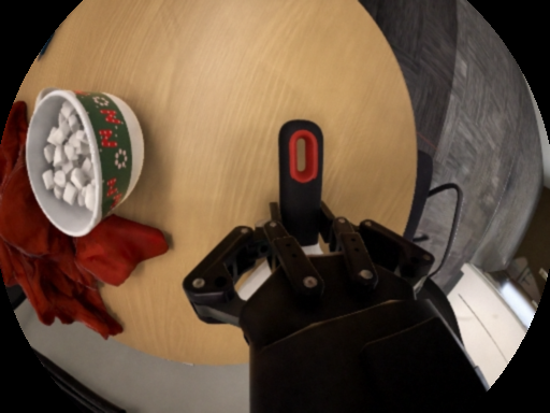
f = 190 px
How far apart, point to point, are the spot at pixel (x=175, y=252) and the spot at pixel (x=357, y=272) (m)? Leave out the unit.
=> 0.221
How far off is the spot at pixel (x=175, y=252) from whoever took this picture (m)? Leave out the unit.
=> 0.222
what depth is the spot at pixel (x=423, y=237) at
(Unit: m) Leave out the unit.
=> 1.219
What's the distance to the spot at pixel (x=280, y=240) from the camera position (m)? Leave out the unit.
=> 0.099
What's the depth of the spot at pixel (x=357, y=272) in this frame (m)? Leave out the unit.
=> 0.076
Range to the spot at pixel (x=138, y=204) (m)? Leave out the unit.
=> 0.190
Along the viewing direction, how far away is the spot at pixel (x=394, y=292) (m)? Leave out the unit.
=> 0.069
